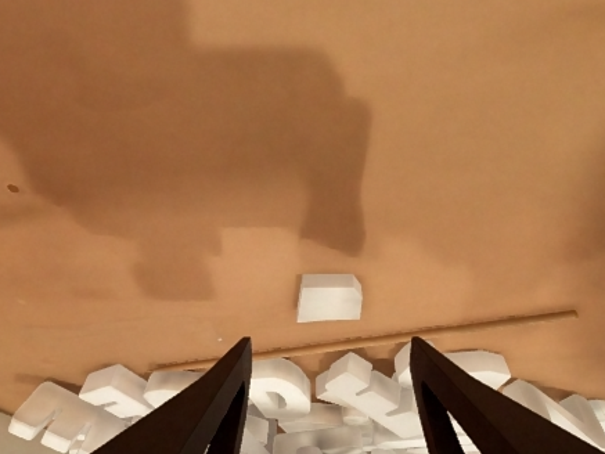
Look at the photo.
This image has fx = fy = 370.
Quick one: lateral offset from the jaws to the wooden stick at pixel 547,319? Tell me briefly.
Probably 115 millimeters to the right.
Which one is closer to the fingertips here, the small white foam scrap at pixel 327,298 or point 75,407? Tell me briefly.
That's the small white foam scrap at pixel 327,298.
Along the gripper's pointing direction, would the wooden stick at pixel 547,319 lie beyond a 30 millimeters advance? Answer yes or no.
Yes
